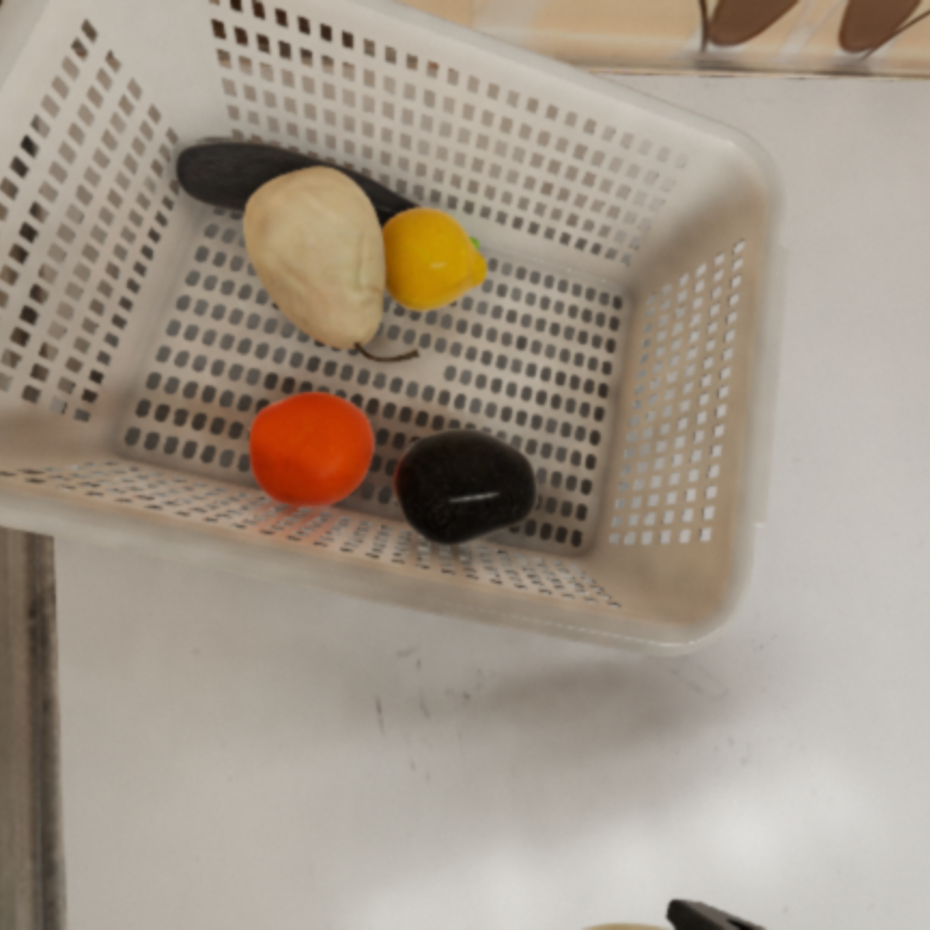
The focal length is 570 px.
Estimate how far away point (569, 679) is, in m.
0.322
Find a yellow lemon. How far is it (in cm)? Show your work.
Pixel: (433, 270)
Endpoints: (385, 283), (465, 232)
Apparent size = √((465 − 385)² + (283 − 232)²) = 95 px
Actual size ≈ 5.1 cm
Distance = focal length × actual size ÷ apparent size = 570 × 5.1 ÷ 95 = 30.6 cm
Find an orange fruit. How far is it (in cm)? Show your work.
Pixel: (306, 438)
Endpoints: (250, 449), (374, 449)
Apparent size = 374 − 250 = 124 px
Actual size ≈ 5.8 cm
Distance = focal length × actual size ÷ apparent size = 570 × 5.8 ÷ 124 = 26.7 cm
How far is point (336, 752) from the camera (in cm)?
29.0
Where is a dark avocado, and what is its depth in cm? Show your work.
Pixel: (431, 483)
Endpoints: (398, 505), (529, 461)
Apparent size = √((529 − 398)² + (505 − 461)²) = 138 px
Actual size ≈ 7.0 cm
Distance = focal length × actual size ÷ apparent size = 570 × 7.0 ÷ 138 = 28.9 cm
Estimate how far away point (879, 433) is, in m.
0.401
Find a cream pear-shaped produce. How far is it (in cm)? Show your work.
Pixel: (341, 265)
Endpoints: (266, 291), (384, 255)
Apparent size = √((384 − 266)² + (291 − 255)²) = 123 px
Actual size ≈ 6.3 cm
Distance = focal length × actual size ÷ apparent size = 570 × 6.3 ÷ 123 = 29.2 cm
